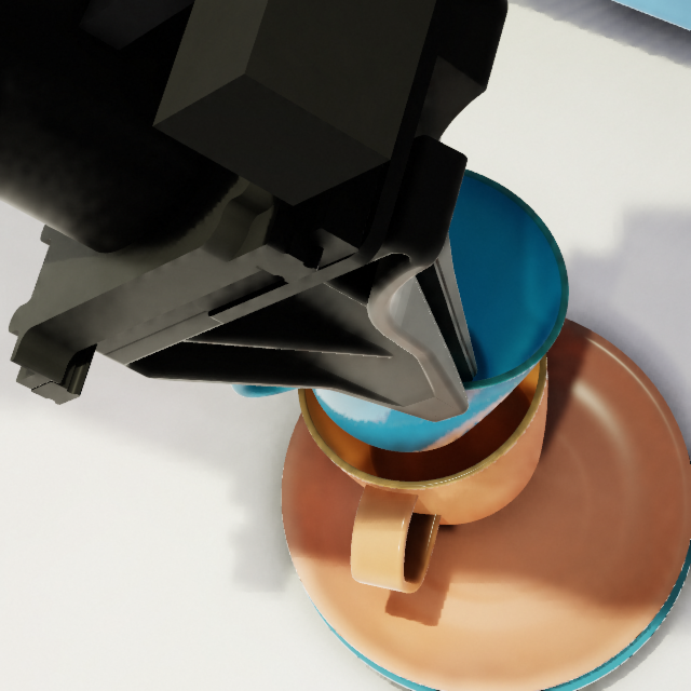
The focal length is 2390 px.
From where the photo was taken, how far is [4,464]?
1.965 feet

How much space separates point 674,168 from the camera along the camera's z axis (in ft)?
2.05

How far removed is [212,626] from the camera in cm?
58.2

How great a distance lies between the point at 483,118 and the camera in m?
0.63

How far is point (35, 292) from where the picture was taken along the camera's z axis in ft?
1.47

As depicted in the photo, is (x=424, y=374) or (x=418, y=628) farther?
(x=418, y=628)

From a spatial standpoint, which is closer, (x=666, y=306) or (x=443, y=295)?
(x=443, y=295)

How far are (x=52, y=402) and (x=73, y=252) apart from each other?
171mm

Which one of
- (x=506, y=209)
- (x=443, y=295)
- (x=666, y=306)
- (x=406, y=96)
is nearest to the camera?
(x=406, y=96)

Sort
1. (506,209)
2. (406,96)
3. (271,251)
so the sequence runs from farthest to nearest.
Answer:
(506,209)
(271,251)
(406,96)

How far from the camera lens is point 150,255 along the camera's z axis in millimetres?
407

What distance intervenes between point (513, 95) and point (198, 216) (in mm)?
251

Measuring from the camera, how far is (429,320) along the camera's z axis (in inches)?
18.33

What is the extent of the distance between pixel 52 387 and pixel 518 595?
0.558ft

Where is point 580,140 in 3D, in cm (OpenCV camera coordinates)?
(6.2, -5.4, 62.9)

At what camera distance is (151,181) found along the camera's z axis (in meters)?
0.41

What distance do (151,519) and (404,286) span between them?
0.17m

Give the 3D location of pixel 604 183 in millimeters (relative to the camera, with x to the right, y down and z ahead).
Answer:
(68, -42, 624)

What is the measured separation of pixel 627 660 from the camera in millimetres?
576

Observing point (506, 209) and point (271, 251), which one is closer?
point (271, 251)

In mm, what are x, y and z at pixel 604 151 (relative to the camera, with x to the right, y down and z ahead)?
(68, -51, 627)

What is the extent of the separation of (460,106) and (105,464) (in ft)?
0.70

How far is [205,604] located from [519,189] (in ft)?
0.45
